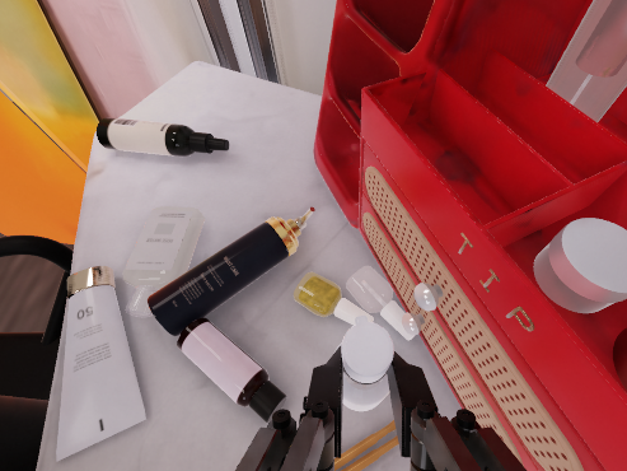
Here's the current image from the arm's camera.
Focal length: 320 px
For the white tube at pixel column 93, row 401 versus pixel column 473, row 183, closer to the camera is pixel column 473, row 183.
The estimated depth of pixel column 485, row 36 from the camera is 17 centimetres.
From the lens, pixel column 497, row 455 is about 9 centimetres away.
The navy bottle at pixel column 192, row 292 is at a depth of 28 centimetres.
